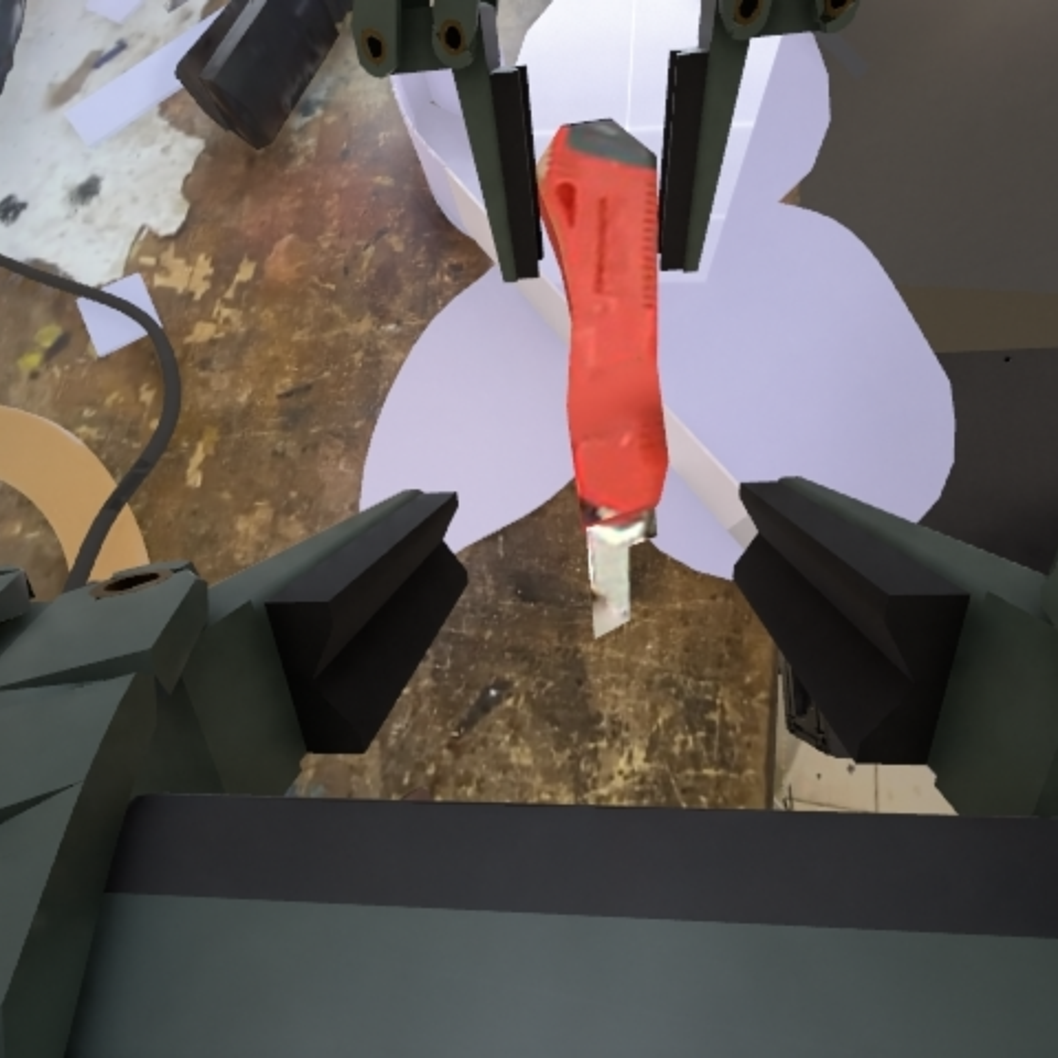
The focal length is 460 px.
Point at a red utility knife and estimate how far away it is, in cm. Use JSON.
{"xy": [607, 404], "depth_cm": 14.4}
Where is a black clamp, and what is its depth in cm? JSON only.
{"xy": [292, 36], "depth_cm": 33.9}
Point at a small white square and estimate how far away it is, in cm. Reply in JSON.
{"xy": [109, 322], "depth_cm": 33.2}
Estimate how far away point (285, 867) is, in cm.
2.1
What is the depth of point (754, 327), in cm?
28.6
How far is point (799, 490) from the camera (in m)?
0.082
